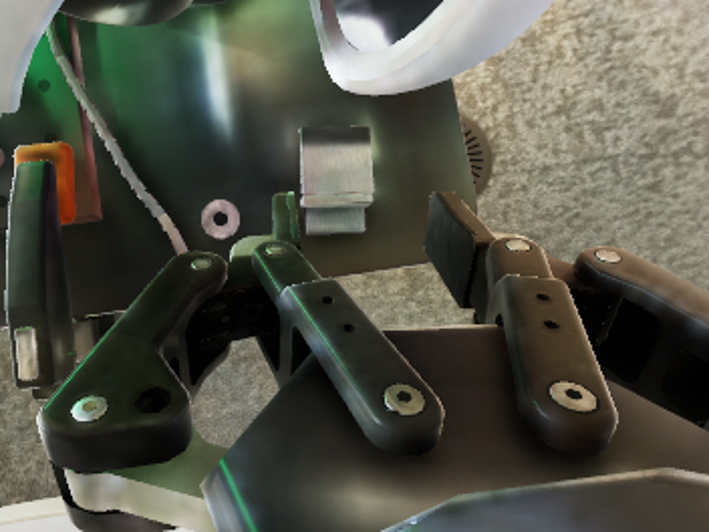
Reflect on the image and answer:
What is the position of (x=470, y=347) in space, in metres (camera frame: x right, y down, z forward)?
(0.020, 0.015, 0.100)

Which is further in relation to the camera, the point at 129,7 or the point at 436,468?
the point at 129,7

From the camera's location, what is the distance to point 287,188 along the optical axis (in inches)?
9.33

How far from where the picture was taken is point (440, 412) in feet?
0.25

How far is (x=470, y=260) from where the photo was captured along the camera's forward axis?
0.471 feet

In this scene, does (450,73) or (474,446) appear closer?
(474,446)

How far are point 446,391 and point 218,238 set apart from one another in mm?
164

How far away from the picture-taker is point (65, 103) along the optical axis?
0.681 feet

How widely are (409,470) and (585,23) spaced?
1372mm

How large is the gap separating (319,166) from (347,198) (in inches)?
0.76

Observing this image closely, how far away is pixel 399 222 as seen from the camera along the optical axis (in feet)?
0.81

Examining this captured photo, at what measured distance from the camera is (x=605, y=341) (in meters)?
0.14

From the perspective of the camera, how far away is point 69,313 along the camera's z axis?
195mm

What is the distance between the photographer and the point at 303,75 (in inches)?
9.56

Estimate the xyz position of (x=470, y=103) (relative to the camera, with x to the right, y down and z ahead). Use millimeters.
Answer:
(238, -353, 1163)

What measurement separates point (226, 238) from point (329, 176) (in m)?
0.06

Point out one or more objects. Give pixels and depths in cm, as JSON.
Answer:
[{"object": "stepped metal block", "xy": [333, 184], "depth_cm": 22.6}, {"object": "cord", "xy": [174, 236], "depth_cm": 20.2}]

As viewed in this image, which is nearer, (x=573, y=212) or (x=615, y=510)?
(x=615, y=510)
